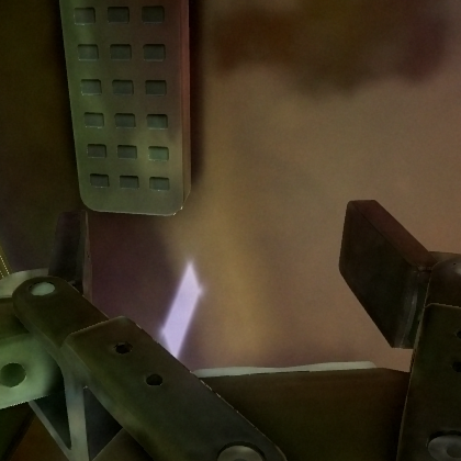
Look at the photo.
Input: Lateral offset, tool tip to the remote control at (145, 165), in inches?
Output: 0.5 inches to the left, roughly.
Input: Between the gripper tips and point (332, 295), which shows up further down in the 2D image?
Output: In the 2D image, point (332, 295) appears further down.
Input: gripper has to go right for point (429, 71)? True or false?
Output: true
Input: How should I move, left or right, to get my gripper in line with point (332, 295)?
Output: Going by the photo, right.
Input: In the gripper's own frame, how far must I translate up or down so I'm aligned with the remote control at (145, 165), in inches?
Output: It's 0.4 inches down.
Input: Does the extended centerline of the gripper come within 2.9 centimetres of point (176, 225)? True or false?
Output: false
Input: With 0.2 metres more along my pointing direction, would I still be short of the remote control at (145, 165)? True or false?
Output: false
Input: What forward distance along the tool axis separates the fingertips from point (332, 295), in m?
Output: 0.083 metres from the fingertips.
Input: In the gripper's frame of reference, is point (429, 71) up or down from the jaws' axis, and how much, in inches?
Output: Shift 1.1 inches up.
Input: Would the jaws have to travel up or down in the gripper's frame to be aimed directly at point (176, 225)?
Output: Go down.
